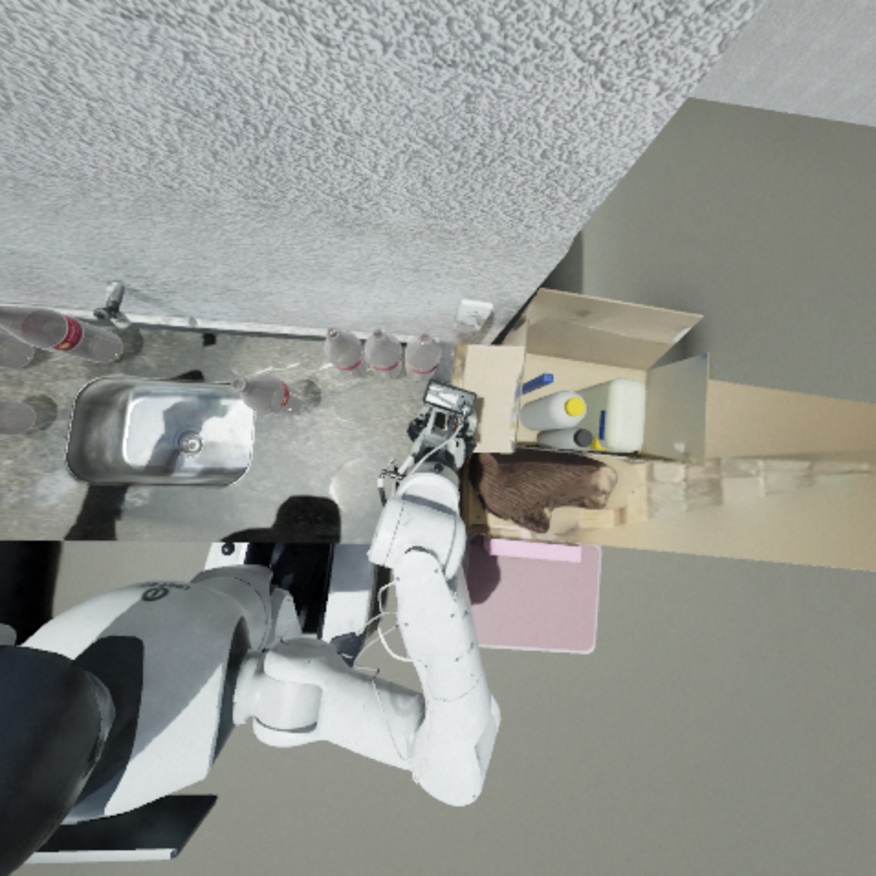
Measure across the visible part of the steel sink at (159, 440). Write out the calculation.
Real size ≈ 27.5 cm
Endpoints: (158, 487), (162, 377)
Apparent size = √((162 − 158)² + (487 − 377)²) = 110 px
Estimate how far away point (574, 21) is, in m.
0.283
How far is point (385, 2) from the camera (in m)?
0.276
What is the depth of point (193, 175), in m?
0.468
